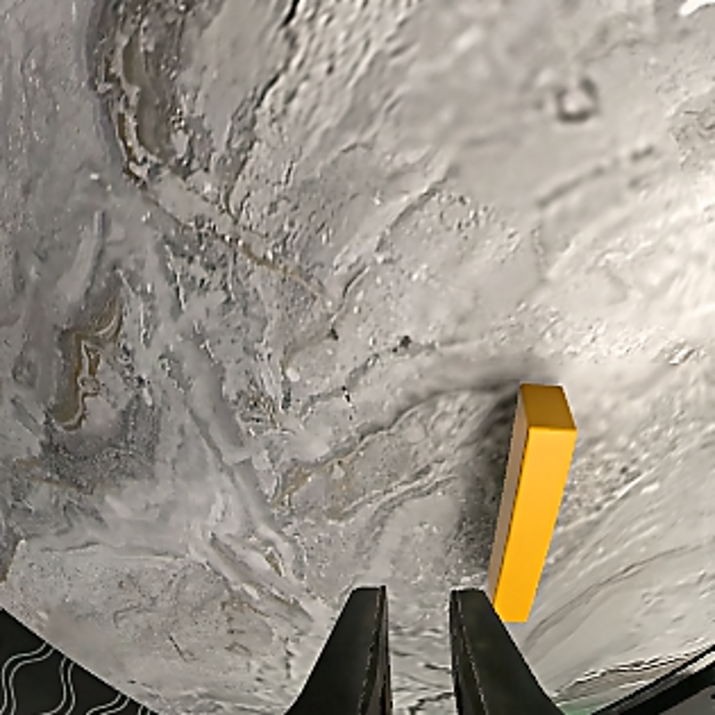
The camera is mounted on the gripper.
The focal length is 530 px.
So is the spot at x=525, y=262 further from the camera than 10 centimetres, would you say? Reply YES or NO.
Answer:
YES
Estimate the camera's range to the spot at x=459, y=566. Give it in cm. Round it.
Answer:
20
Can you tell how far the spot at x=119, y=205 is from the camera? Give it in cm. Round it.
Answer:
16
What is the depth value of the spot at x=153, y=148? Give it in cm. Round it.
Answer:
15
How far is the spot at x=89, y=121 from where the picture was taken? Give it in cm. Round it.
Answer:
15
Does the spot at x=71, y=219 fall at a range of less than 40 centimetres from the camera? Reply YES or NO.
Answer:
YES
